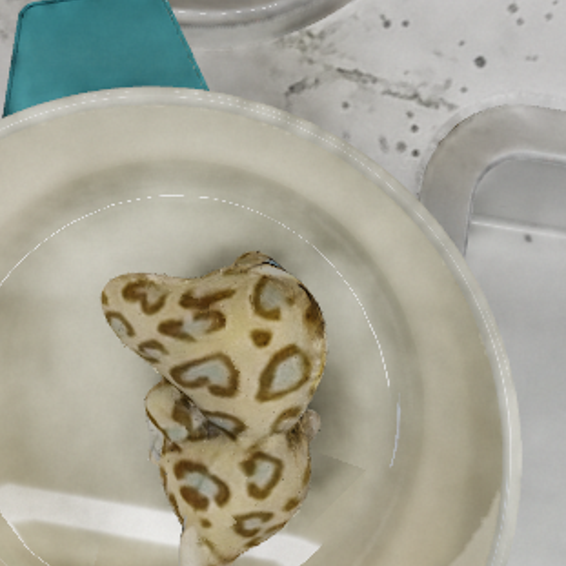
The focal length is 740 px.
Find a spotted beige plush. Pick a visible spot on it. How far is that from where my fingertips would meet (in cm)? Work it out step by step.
Where the fingertips would meet: at (202, 501), depth ≈ 9.2 cm
Spotted beige plush: at (230, 434), depth ≈ 15.0 cm
Forward = object depth − fingertip depth = 15.0 − 9.2 = 5.8 cm
Right of the fingertips ≈ 0.3 cm
Down from the fingertips ≈ 0.5 cm
Straight-line distance = √(forward² + right² + down²) = √(5.8² + 0.3² + 0.5²) = 5.8 cm
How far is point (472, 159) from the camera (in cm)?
20.3
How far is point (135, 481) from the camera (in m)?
0.179
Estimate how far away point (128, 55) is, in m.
0.130
